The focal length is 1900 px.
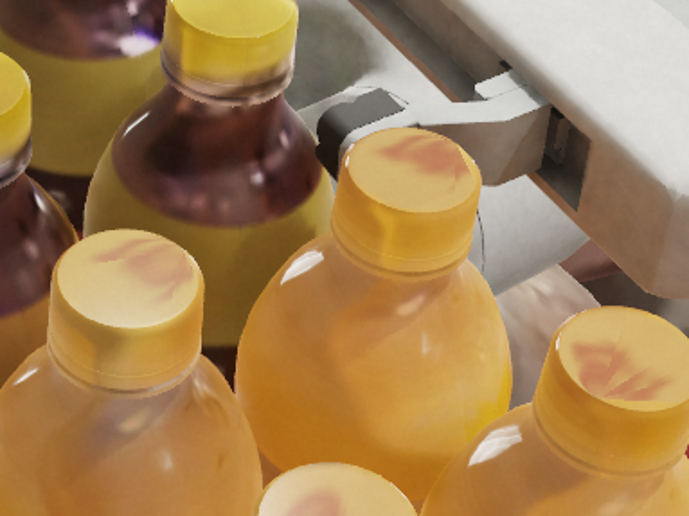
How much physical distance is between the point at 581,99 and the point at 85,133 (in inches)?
5.53

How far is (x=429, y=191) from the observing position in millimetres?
402

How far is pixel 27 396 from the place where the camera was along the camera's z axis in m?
0.390

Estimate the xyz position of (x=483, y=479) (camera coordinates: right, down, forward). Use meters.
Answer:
(0.028, 0.045, 0.394)

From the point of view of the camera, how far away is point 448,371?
1.374 ft

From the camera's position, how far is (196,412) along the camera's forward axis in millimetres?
390

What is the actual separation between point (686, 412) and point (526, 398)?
5.058ft

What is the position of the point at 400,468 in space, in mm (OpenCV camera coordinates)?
(12, 46, 424)

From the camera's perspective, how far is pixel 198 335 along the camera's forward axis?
0.377m

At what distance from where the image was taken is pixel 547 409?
37.5cm

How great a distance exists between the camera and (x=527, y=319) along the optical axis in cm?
195.4

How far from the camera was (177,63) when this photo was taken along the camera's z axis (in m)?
0.436

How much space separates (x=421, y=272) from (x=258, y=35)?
0.223ft

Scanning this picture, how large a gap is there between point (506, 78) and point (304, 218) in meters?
0.060

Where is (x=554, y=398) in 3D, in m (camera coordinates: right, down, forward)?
(0.040, 0.027, 0.372)

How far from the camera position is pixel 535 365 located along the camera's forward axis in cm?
192.2
